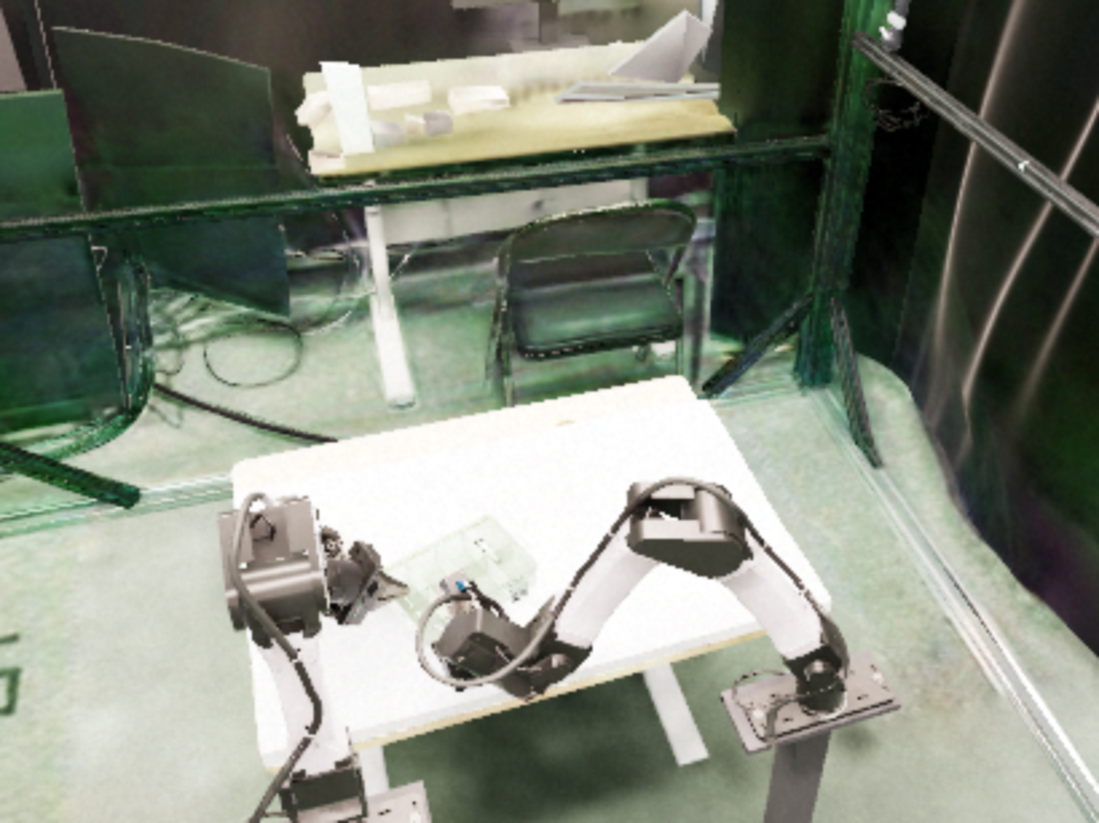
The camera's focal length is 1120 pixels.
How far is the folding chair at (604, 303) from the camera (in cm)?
255.6
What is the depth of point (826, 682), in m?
1.39
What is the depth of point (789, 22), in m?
2.57
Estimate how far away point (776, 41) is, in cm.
259.5
